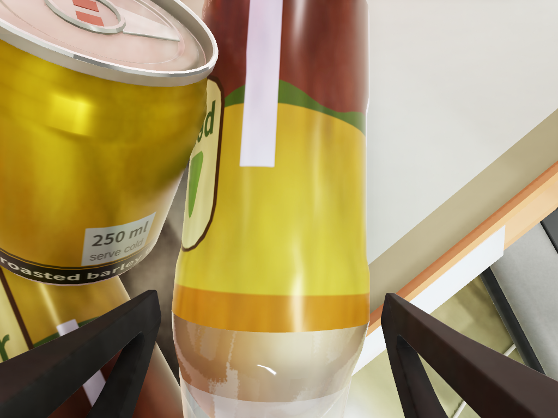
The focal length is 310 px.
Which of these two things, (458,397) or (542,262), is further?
(458,397)

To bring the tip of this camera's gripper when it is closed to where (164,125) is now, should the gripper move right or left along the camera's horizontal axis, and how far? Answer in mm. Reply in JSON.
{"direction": "left", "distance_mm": 27}

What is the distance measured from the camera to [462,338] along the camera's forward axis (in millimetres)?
77

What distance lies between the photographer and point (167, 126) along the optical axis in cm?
8.1

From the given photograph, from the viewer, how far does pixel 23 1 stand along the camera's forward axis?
0.224 ft

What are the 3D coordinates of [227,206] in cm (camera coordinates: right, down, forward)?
(-1.5, -0.1, 9.1)

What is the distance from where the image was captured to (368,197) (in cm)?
15.2

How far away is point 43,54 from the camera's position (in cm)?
5.8

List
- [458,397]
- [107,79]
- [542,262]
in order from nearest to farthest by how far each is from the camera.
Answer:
[107,79], [542,262], [458,397]

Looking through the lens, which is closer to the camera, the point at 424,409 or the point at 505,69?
the point at 424,409

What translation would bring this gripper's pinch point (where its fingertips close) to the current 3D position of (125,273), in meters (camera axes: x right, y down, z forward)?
(-0.082, 0.000, 0.056)

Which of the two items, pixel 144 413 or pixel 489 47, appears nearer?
pixel 144 413

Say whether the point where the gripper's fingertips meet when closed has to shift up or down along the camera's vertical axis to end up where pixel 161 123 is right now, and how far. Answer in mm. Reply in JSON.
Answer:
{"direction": "up", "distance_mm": 57}

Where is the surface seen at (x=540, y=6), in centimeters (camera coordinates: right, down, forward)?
(12.7, -9.9, 15.2)

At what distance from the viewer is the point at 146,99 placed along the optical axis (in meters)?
0.073

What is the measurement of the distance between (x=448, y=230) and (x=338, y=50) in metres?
0.093

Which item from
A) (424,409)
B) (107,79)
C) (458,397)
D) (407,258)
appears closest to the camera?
(107,79)

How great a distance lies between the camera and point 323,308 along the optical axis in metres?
0.089

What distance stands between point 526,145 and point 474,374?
12.3cm

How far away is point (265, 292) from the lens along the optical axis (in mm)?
83

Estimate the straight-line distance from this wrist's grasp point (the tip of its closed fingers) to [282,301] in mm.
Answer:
33

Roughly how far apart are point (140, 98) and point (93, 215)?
3.9cm

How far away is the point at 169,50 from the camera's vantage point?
8.5 cm

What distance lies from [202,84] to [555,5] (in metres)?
0.178

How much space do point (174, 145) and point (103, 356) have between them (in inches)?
2.28

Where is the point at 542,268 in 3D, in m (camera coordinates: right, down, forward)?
(0.668, 0.150, 0.791)

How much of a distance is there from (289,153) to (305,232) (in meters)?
0.024
